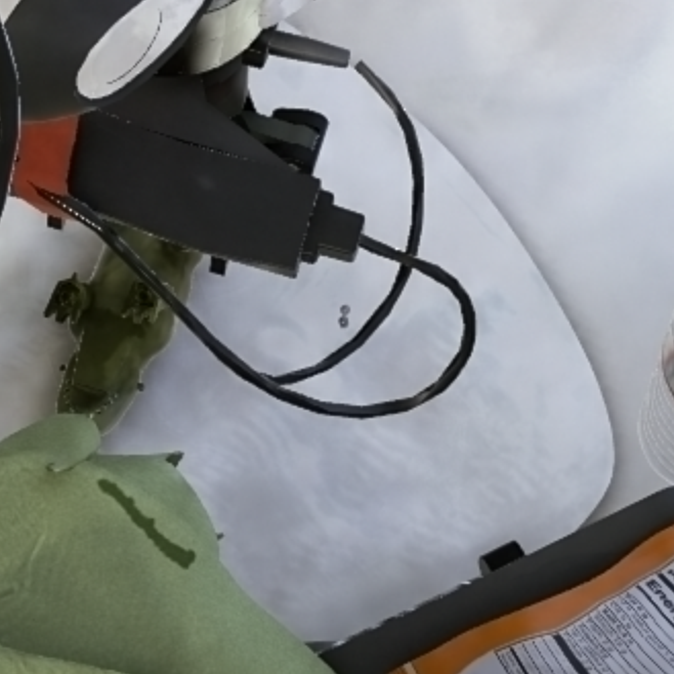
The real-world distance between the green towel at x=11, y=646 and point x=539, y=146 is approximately 0.4 m.
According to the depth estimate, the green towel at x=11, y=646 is 1.1 m from the camera.
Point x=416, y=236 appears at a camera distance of 1.2 m.
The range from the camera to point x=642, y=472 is 1.3 m.
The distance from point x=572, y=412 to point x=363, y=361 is 0.1 m.
